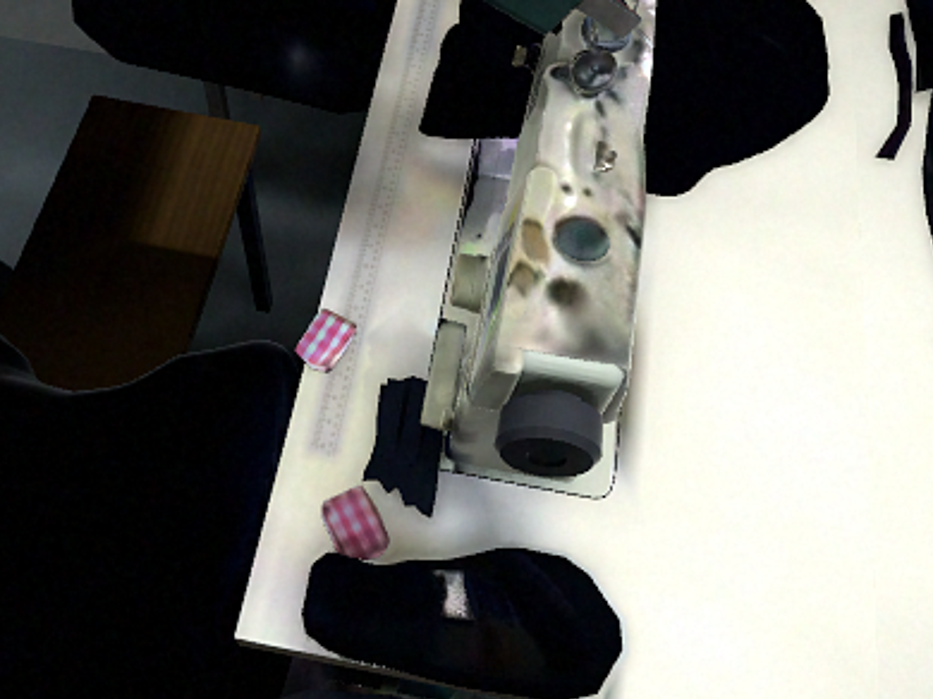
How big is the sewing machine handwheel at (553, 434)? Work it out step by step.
True span ≈ 7.1 cm
Opposite edges: (495, 434), (602, 434)
Span in pixels = 602 - 495 = 107 px
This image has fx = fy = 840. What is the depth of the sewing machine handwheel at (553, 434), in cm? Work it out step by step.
Depth = focal length × true span / span in pixels = 840 × 7.1 / 107 = 55.7 cm
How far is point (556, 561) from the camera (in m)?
0.721
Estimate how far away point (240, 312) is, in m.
1.713
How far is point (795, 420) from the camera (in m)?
0.798
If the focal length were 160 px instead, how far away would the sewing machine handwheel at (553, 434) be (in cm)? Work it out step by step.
Depth = focal length × true span / span in pixels = 160 × 7.1 / 107 = 10.6 cm
